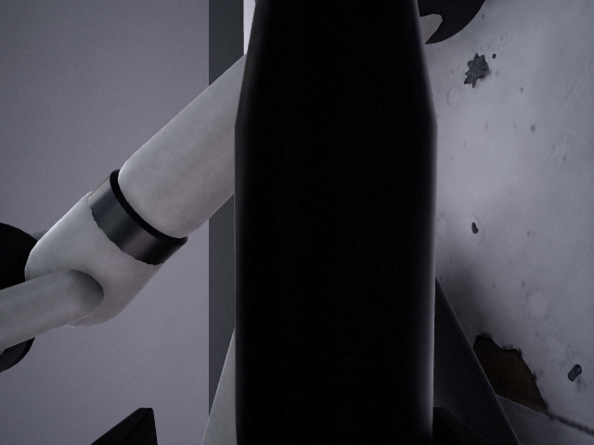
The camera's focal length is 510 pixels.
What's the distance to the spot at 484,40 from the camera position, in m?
Depth: 0.451 meters.
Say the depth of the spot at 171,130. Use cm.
29.8 centimeters, roughly.
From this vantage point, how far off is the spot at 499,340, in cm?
Depth: 43.2 centimeters.
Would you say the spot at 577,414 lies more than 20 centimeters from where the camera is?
Yes
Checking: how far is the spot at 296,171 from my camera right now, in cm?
About 7.3 centimeters.
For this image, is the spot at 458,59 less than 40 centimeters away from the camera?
No
